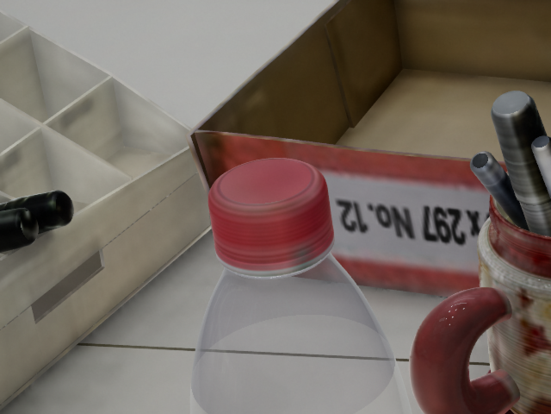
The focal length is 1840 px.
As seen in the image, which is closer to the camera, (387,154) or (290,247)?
(290,247)

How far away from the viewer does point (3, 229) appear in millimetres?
804

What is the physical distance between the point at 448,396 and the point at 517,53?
0.361 metres

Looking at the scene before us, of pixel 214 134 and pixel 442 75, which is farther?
pixel 442 75

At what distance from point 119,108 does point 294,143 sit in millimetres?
124

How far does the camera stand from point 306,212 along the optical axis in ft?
1.567

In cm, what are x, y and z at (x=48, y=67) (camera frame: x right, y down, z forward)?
(-11.7, -7.2, 95.0)

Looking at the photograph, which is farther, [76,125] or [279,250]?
[76,125]

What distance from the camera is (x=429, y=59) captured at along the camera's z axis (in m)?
1.055

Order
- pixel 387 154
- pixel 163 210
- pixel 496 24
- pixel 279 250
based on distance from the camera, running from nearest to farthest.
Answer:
pixel 279 250 < pixel 387 154 < pixel 163 210 < pixel 496 24

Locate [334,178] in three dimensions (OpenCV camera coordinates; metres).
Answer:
(0.027, -0.013, 0.850)

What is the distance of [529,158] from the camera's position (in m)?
0.680

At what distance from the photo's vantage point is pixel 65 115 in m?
0.904

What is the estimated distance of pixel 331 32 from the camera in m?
0.989

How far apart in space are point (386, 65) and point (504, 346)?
34.1 centimetres

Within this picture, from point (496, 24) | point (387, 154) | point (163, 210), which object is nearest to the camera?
point (387, 154)

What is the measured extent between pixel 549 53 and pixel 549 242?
0.337 m

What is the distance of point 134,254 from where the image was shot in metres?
0.882

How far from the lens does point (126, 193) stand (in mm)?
871

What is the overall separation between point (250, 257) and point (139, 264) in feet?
1.343

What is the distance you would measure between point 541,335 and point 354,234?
0.165 meters

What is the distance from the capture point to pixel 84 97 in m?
0.914

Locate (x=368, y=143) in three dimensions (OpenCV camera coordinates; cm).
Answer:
(5.0, -3.4, 98.8)
